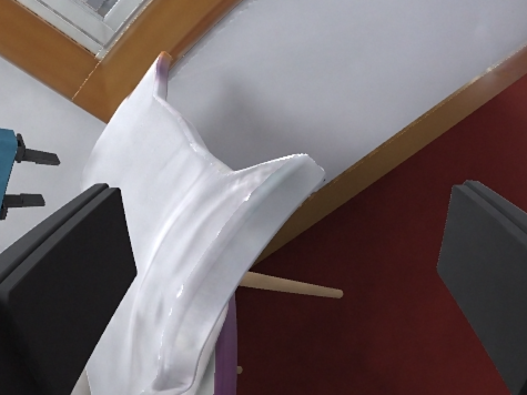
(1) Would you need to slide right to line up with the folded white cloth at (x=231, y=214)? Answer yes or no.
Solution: No
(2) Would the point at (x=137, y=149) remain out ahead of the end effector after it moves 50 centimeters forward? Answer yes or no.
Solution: No
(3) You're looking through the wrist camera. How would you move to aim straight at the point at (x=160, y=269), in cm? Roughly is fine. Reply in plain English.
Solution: Needs 7 centimeters left and 7 centimeters down to point at the point at (x=160, y=269).
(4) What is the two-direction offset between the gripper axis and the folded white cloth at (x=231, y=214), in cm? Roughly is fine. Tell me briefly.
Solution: Move 3 centimeters left and 4 centimeters down.
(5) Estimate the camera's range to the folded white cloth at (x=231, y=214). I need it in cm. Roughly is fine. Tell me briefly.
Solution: It's roughly 18 centimeters from the lens.
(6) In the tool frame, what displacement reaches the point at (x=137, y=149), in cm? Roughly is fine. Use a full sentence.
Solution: Move the gripper 18 centimeters left, 5 centimeters down and 34 centimeters forward.
